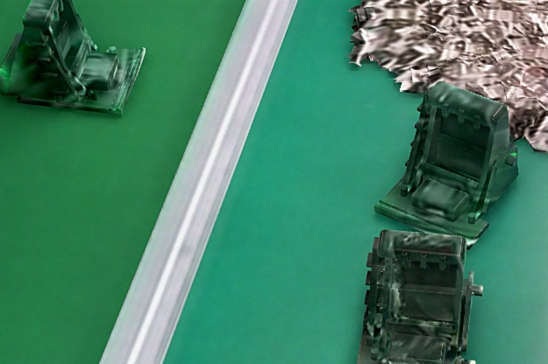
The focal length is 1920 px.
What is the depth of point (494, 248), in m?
0.975
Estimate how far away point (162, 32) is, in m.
1.107
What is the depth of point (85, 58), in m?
1.070
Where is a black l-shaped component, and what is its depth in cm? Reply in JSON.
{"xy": [414, 344], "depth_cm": 91.1}
